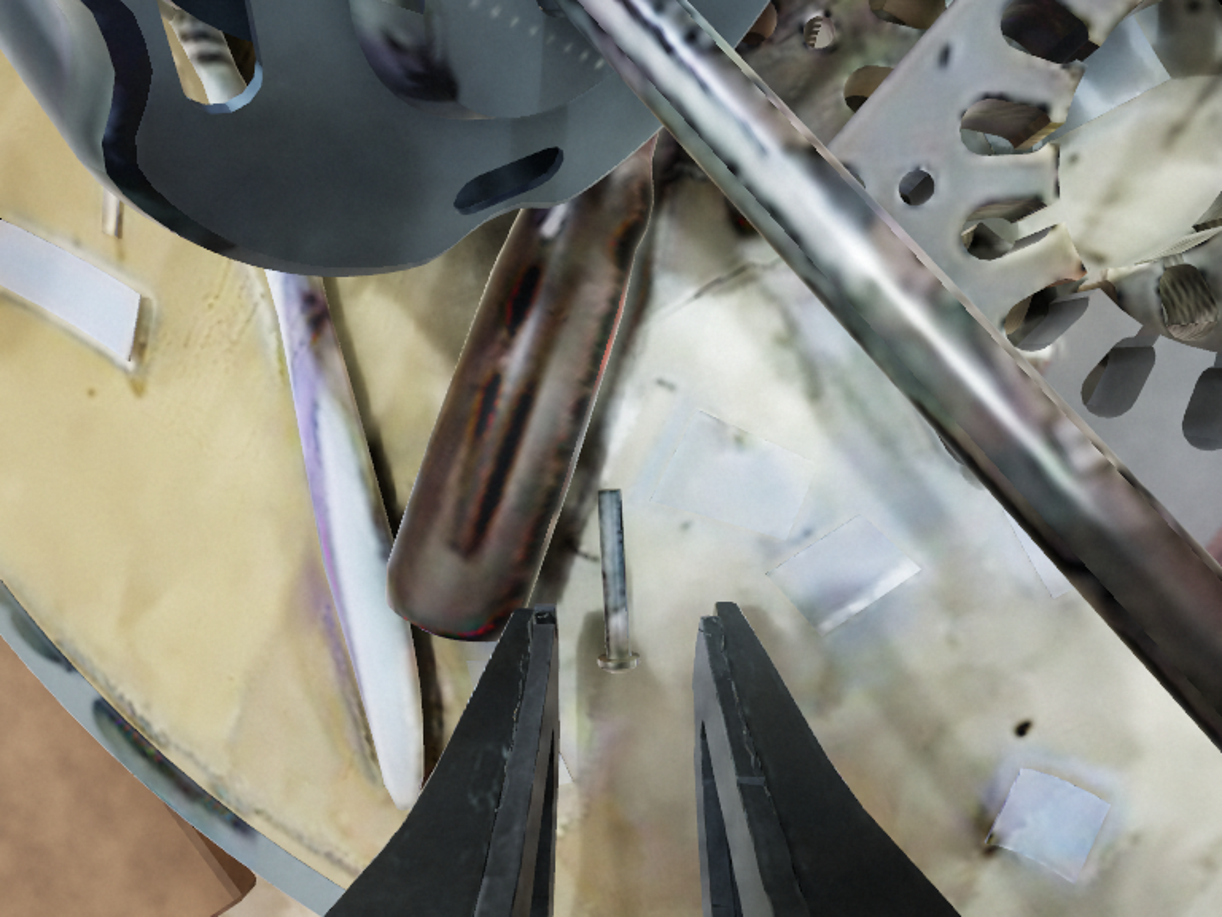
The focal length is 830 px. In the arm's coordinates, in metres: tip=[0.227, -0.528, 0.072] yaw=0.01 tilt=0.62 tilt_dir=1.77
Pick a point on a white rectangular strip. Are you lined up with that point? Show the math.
White rectangular strip: at (62, 282)
Going straight down, the gripper lands at: (643, 590)
Error right in the picture: about -0.096 m
Error up in the picture: about 0.048 m
Picture right, in the arm's axes = (cos(yaw), sin(yaw)) = (cos(0.01), sin(0.01)) = (1.000, 0.010)
Picture up, in the arm's axes = (-sin(yaw), cos(yaw)) = (-0.010, 1.000)
Move = error right * picture right + error up * picture up = -0.096 * (1.000, 0.010) + 0.048 * (-0.010, 1.000) = (-0.096, 0.047) m
Target = tip + move = (0.227, -0.528) + (-0.096, 0.047) = (0.131, -0.481) m
Length of the move = sqrt((-0.096)^2 + 0.047^2) = 0.107 m
Lined up (within 0.02 m)? 0.107 >= 0.02, so no
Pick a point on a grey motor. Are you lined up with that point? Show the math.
Grey motor: at (341, 188)
Going straight down, the gripper lands at: (643, 590)
Error right in the picture: about -0.022 m
Error up in the picture: about 0.051 m
Picture right, in the arm's axes = (cos(yaw), sin(yaw)) = (cos(0.01), sin(0.01)) = (1.000, 0.010)
Picture up, in the arm's axes = (-sin(yaw), cos(yaw)) = (-0.010, 1.000)
Move = error right * picture right + error up * picture up = -0.022 * (1.000, 0.010) + 0.051 * (-0.010, 1.000) = (-0.023, 0.051) m
Target = tip + move = (0.227, -0.528) + (-0.023, 0.051) = (0.204, -0.477) m
Length of the move = sqrt((-0.023)^2 + 0.051^2) = 0.056 m
Lined up (within 0.02 m)? 0.056 >= 0.02, so no
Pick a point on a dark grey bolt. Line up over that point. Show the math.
Dark grey bolt: at (611, 500)
Going straight down, the gripper lands at: (643, 590)
Error right in the picture: about -0.004 m
Error up in the picture: about 0.015 m
Picture right, in the arm's axes = (cos(yaw), sin(yaw)) = (cos(0.01), sin(0.01)) = (1.000, 0.010)
Picture up, in the arm's axes = (-sin(yaw), cos(yaw)) = (-0.010, 1.000)
Move = error right * picture right + error up * picture up = -0.004 * (1.000, 0.010) + 0.015 * (-0.010, 1.000) = (-0.004, 0.015) m
Target = tip + move = (0.227, -0.528) + (-0.004, 0.015) = (0.223, -0.513) m
Length of the move = sqrt((-0.004)^2 + 0.015^2) = 0.016 m
Lined up before the move (within 0.02 m)? 0.016 < 0.02, so yes
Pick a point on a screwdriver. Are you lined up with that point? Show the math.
Screwdriver: at (551, 358)
Going straight down, the gripper lands at: (643, 590)
Error right in the picture: about -0.010 m
Error up in the picture: about 0.036 m
Picture right, in the arm's axes = (cos(yaw), sin(yaw)) = (cos(0.01), sin(0.01)) = (1.000, 0.010)
Picture up, in the arm's axes = (-sin(yaw), cos(yaw)) = (-0.010, 1.000)
Move = error right * picture right + error up * picture up = -0.010 * (1.000, 0.010) + 0.036 * (-0.010, 1.000) = (-0.010, 0.036) m
Target = tip + move = (0.227, -0.528) + (-0.010, 0.036) = (0.217, -0.492) m
Length of the move = sqrt((-0.010)^2 + 0.036^2) = 0.037 m
Lined up (within 0.02 m)? 0.037 >= 0.02, so no
